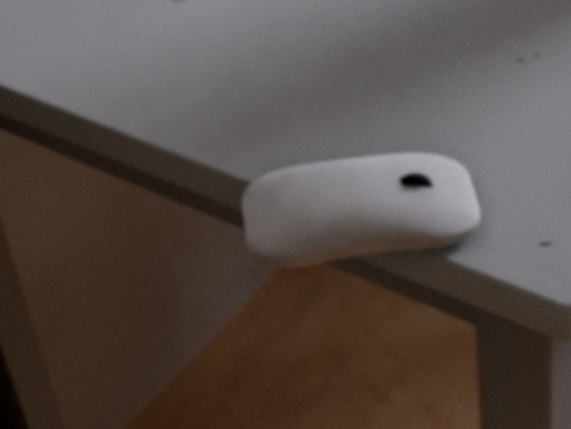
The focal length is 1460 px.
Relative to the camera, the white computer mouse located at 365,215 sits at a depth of 63.9 cm.
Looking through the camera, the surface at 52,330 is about 138.8 cm away.
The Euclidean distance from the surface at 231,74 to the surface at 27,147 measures 54.8 cm.
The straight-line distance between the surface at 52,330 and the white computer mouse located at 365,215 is 79.9 cm.
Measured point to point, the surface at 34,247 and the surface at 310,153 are 66.7 cm apart.
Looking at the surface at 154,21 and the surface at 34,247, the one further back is the surface at 34,247.
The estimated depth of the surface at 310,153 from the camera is 70.7 cm.
